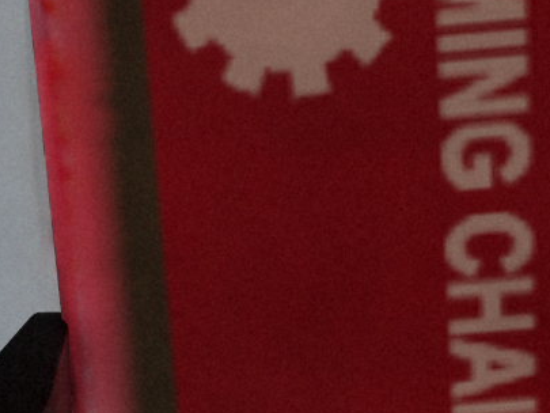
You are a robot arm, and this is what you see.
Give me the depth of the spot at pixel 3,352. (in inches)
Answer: 3.7 inches
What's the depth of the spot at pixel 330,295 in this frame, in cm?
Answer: 10.2 centimetres
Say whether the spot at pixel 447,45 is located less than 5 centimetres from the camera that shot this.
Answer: no
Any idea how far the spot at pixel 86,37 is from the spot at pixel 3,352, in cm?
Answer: 3.2 centimetres
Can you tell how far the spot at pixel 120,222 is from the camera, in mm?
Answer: 99 millimetres
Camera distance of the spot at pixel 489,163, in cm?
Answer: 10.0 centimetres
